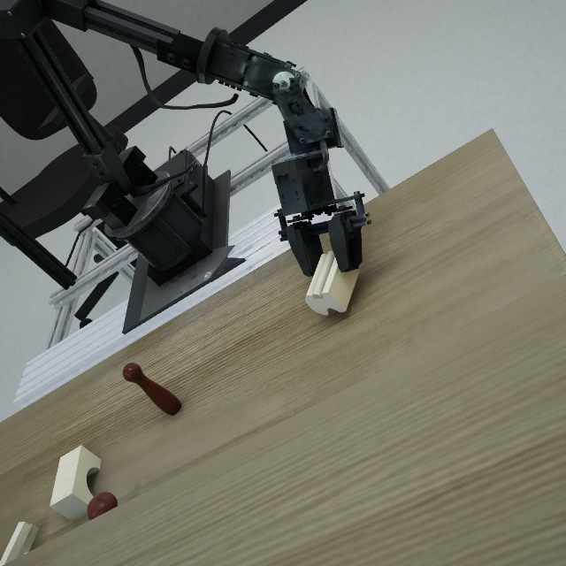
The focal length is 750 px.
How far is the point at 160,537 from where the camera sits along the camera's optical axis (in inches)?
16.31

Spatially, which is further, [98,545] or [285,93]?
[285,93]

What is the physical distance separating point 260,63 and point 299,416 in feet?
1.162

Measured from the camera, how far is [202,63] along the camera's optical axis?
2.122 feet

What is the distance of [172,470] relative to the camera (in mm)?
676

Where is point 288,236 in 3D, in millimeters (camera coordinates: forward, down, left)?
(685, -43, -5)

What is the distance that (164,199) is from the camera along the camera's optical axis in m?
0.883

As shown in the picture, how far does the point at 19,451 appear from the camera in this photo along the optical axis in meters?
0.878

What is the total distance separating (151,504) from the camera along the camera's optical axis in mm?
438

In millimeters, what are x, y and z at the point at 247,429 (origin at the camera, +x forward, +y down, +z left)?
(651, 128, 31)

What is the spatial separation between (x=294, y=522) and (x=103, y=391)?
1.748 feet

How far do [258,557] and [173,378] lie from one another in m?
0.431

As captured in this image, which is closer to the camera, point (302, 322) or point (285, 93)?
point (285, 93)

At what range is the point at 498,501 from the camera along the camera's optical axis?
0.303 meters

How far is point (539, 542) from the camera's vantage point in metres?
0.282

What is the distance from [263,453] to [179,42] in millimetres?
406

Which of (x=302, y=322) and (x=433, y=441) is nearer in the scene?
(x=433, y=441)
